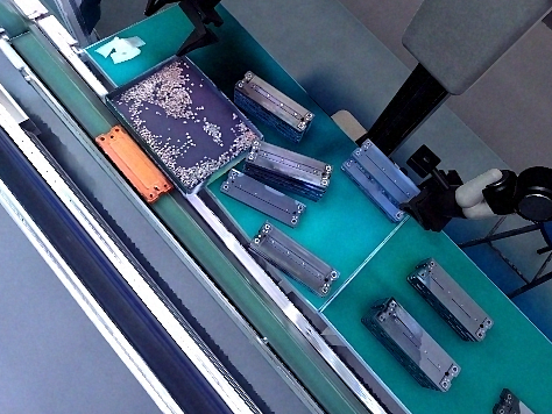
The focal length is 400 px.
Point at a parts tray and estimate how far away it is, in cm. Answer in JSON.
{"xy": [155, 122], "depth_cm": 80.8}
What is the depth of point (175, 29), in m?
0.910
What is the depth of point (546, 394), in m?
0.793
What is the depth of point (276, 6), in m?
1.977
